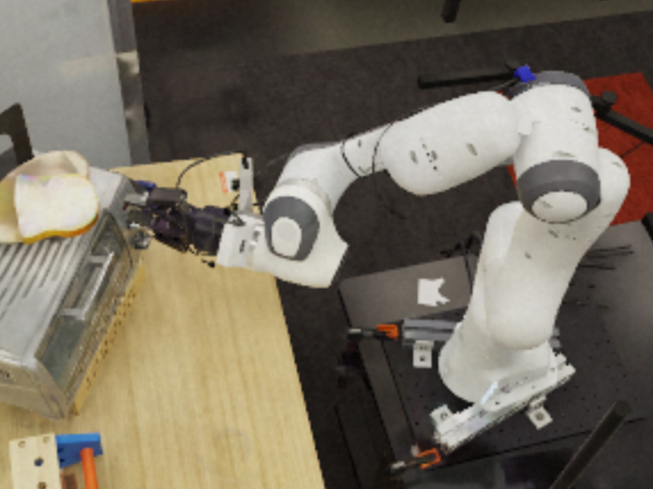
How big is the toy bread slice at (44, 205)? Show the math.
Real span ≈ 13.1 cm
Opposite edges: (16, 210), (97, 197)
Span in the image = √((97 - 16)² + (210 - 197)²) = 82 px
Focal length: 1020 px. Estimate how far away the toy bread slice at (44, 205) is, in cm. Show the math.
Depth = focal length · real span / span in the image = 1020 · 13.1 / 82 = 163.0 cm
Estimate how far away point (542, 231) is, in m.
1.47
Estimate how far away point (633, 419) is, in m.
1.94
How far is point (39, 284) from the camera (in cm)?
162.5
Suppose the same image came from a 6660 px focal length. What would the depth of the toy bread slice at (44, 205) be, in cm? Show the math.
Depth = focal length · real span / span in the image = 6660 · 13.1 / 82 = 1064.0 cm
